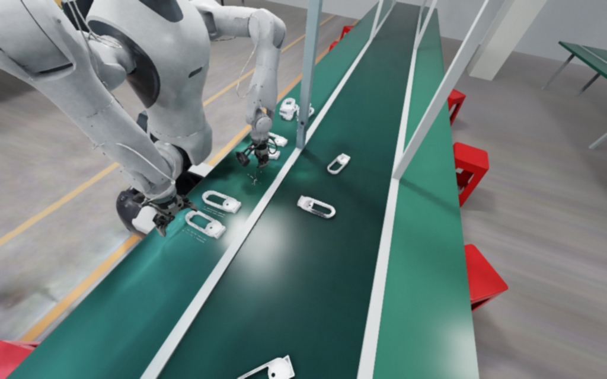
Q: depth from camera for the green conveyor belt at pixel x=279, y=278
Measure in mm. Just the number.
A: 816
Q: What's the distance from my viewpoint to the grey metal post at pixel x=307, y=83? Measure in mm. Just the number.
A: 1020
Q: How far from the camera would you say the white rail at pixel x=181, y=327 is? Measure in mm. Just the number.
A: 682
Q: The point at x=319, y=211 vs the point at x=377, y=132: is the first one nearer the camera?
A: Yes
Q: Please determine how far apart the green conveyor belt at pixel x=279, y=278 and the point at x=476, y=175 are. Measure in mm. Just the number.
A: 1842
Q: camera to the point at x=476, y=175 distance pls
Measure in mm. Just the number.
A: 1842
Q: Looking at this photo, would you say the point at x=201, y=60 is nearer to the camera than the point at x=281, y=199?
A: Yes
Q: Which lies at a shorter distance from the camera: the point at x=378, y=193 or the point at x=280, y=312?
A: point at x=280, y=312
